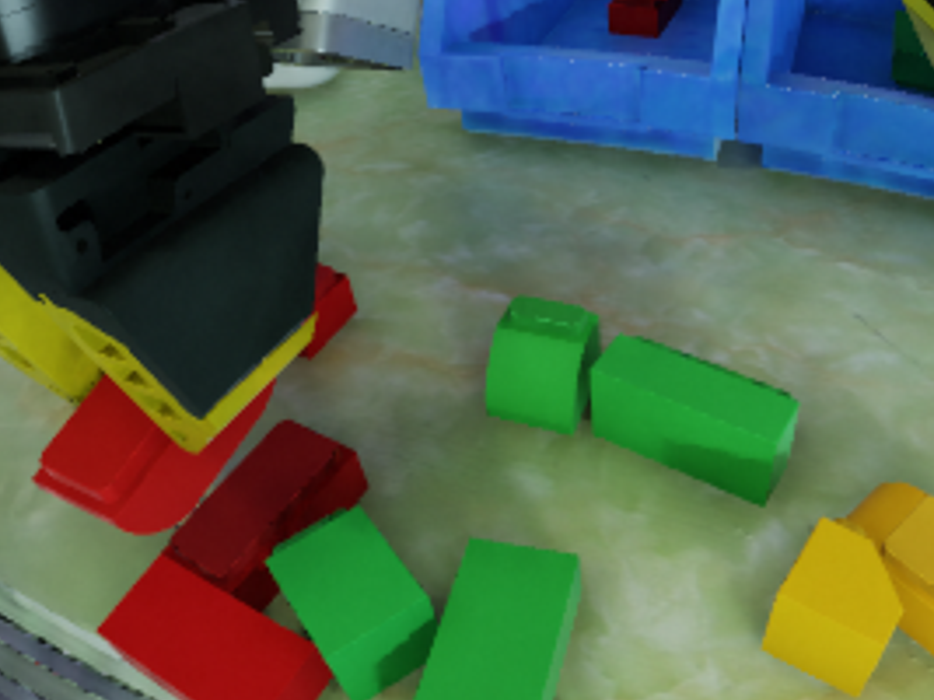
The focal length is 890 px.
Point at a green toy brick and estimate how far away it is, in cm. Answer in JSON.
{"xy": [480, 698], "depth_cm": 21.9}
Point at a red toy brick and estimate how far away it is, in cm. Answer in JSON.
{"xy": [211, 645], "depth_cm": 23.6}
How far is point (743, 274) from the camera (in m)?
0.350
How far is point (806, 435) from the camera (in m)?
0.293
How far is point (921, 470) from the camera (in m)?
0.277
